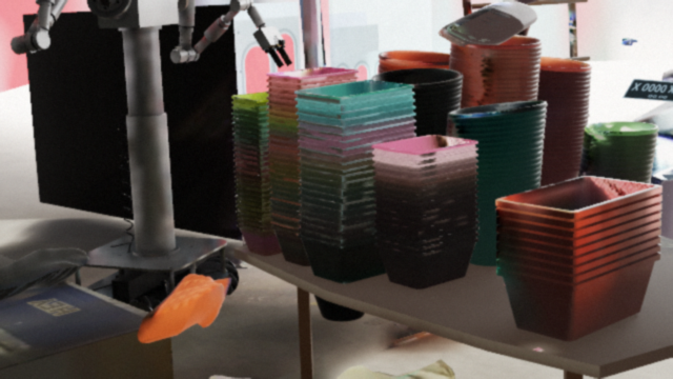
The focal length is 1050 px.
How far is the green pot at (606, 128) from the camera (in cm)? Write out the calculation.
Real size ≈ 21.5 cm
Opposite edges: (584, 128), (658, 128)
Size in pixels = 658 − 584 = 74 px
Distance = focal length × real size ÷ size in pixels = 1050 × 21.5 ÷ 74 = 305.1 cm
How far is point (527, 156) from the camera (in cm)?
312.9
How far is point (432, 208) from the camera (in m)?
2.988
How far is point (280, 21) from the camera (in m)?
5.080
